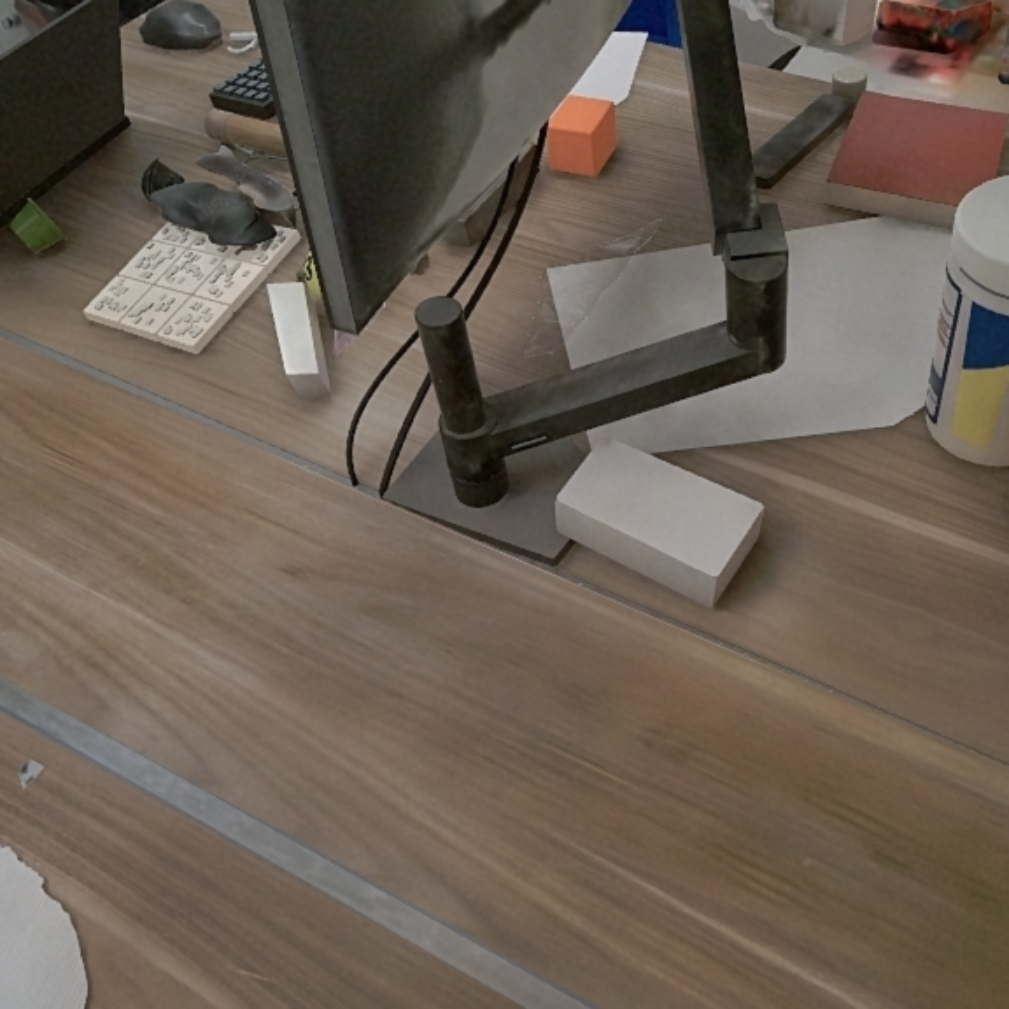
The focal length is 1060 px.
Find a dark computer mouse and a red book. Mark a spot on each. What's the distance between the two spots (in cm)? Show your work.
Dark computer mouse: pixel (184, 32), depth ≈ 139.7 cm
Red book: pixel (945, 167), depth ≈ 110.0 cm
Offset across the image ≈ 95.7 cm
Depth offset = 139.7 − 110.0 = 29.7 cm
Distance = √(offset across the image² + depth offset²) = √(95.7² + 29.7²) = 100.2 cm
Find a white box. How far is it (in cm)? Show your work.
Position in the image: (715, 535)
Edges: (573, 474), (744, 559)
Size in the image = √((744 − 573)² + (559 − 474)²) = 191 px
True size ≈ 14.9 cm
Distance = focal length × true size / size in the image = 1060 × 14.9 / 191 = 82.7 cm
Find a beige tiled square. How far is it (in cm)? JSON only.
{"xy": [176, 305], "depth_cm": 106.7}
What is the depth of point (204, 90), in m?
1.351
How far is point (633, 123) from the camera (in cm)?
124.2
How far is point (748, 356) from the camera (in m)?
0.814
